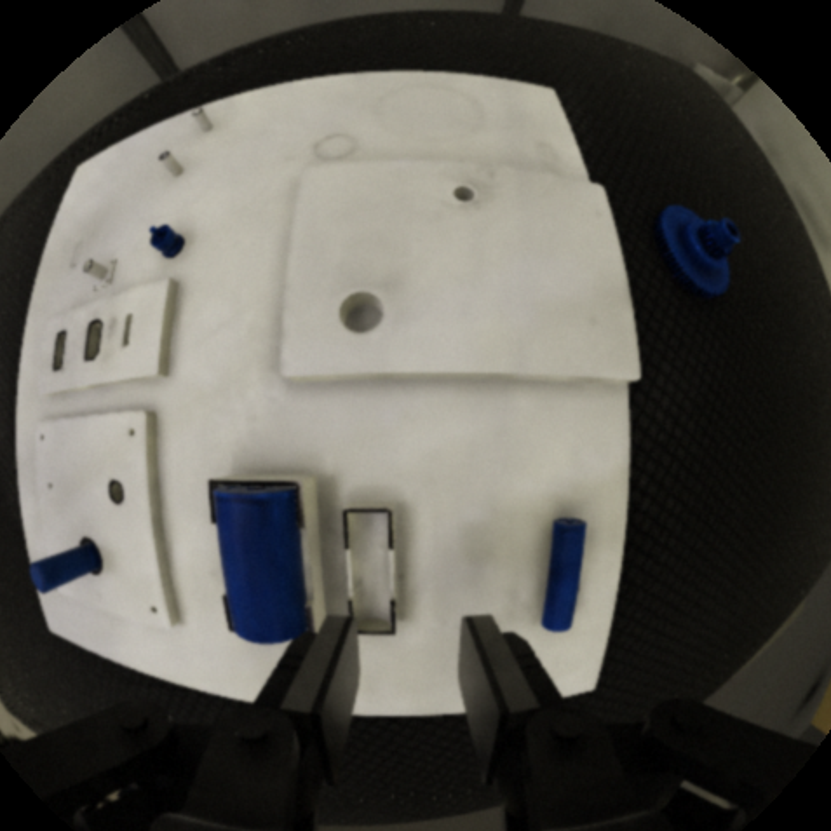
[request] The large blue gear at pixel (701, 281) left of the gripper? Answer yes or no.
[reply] no
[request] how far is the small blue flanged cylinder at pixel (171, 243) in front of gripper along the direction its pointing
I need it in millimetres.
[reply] 59
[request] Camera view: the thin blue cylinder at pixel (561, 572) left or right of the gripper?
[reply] right
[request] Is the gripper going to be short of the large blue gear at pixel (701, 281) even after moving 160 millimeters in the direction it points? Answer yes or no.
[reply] no
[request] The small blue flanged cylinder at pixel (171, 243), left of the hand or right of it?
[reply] left
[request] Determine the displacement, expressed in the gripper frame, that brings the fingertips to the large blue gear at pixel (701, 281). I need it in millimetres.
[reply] right: 169, then up: 144, then forward: 68
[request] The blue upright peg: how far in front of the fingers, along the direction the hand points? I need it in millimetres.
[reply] 42
